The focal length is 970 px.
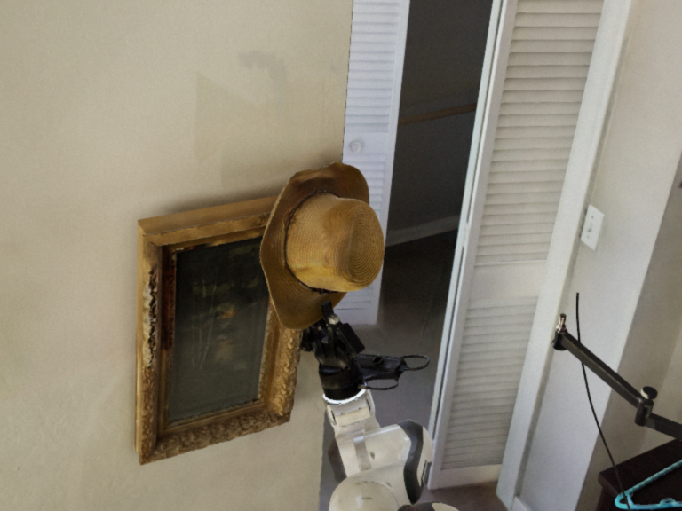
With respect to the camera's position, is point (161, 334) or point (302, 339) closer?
point (161, 334)

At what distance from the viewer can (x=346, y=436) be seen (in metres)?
1.760

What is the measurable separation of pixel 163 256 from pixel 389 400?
2.116 m

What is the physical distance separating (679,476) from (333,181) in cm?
118.8

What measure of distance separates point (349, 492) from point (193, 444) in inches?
18.44

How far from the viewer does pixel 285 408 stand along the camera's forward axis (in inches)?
74.38

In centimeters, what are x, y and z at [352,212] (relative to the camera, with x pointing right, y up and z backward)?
(1.8, 7.0, -157.8)

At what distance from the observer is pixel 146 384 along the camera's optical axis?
1.662 meters

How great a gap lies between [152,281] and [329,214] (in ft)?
0.991

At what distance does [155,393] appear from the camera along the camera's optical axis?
5.575ft

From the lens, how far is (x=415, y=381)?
11.944 ft

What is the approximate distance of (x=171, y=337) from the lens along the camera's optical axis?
1.662 m

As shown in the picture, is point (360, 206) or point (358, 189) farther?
point (358, 189)

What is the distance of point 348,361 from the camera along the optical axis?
68.46 inches

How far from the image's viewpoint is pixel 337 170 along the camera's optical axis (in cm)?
167.4

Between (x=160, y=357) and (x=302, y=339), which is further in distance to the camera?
(x=302, y=339)

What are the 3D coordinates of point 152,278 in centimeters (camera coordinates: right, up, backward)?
(-29.7, -3.6, -153.0)
